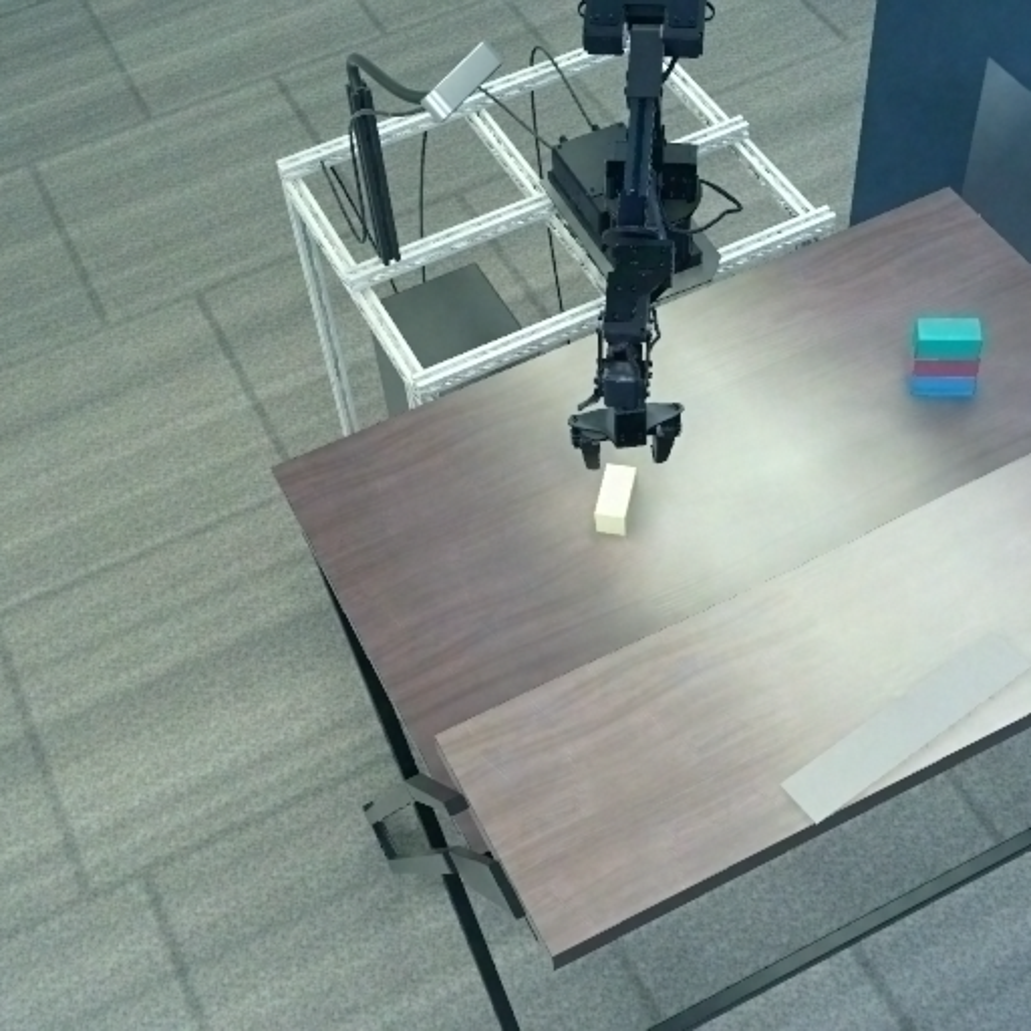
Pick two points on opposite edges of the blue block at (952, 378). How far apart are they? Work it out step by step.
Actual size ≈ 6.3 cm
Edge pixels: (910, 378), (976, 378)
Size in the image = 976 - 910 = 66 px
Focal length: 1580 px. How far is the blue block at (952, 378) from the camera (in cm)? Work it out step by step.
Depth = focal length × actual size / size in the image = 1580 × 6.3 / 66 = 150.8 cm
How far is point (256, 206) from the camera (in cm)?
287.5
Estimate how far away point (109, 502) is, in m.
2.474
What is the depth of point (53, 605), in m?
2.361
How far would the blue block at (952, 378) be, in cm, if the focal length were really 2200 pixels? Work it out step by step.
Depth = focal length × actual size / size in the image = 2200 × 6.3 / 66 = 210.0 cm
